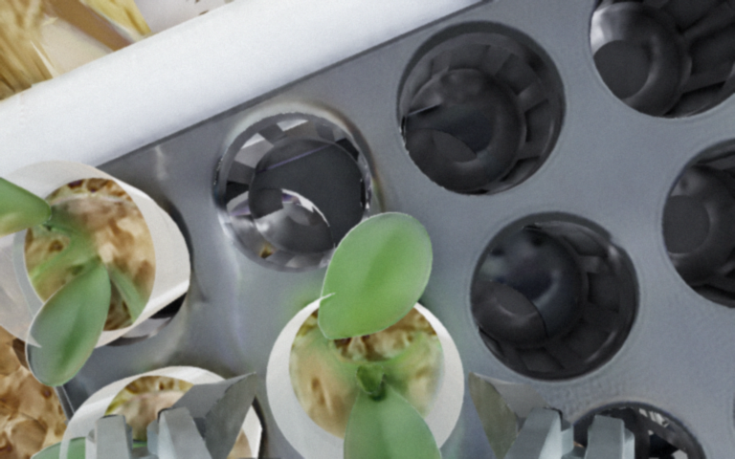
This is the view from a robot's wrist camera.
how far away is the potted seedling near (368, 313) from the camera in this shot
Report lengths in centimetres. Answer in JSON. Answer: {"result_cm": 17.9}
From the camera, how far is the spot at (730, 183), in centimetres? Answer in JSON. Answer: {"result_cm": 24.7}
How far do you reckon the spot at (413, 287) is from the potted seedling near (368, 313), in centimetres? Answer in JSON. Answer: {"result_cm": 2.1}
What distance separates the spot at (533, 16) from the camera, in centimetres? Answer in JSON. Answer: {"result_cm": 20.6}
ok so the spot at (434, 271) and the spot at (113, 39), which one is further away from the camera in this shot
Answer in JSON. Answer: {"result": "spot at (113, 39)"}
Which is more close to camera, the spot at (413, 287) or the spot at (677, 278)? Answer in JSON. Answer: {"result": "spot at (413, 287)"}
